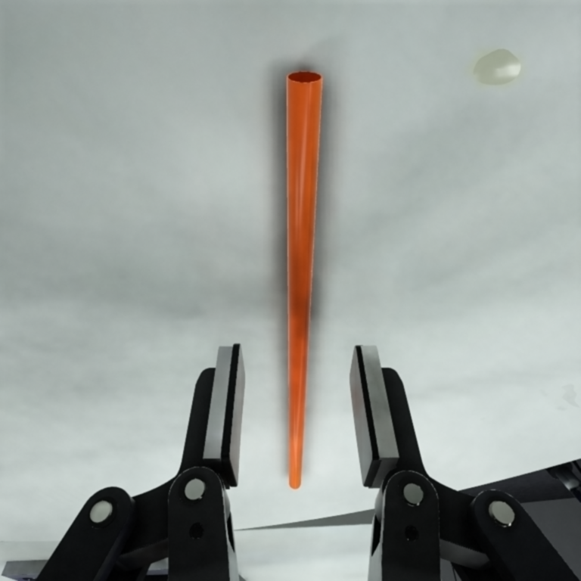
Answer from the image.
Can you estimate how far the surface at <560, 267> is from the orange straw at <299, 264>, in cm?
9
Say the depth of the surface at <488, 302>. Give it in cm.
15
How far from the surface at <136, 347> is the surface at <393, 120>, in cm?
13
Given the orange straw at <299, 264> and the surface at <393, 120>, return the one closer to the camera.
surface at <393, 120>
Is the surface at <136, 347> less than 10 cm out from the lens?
no
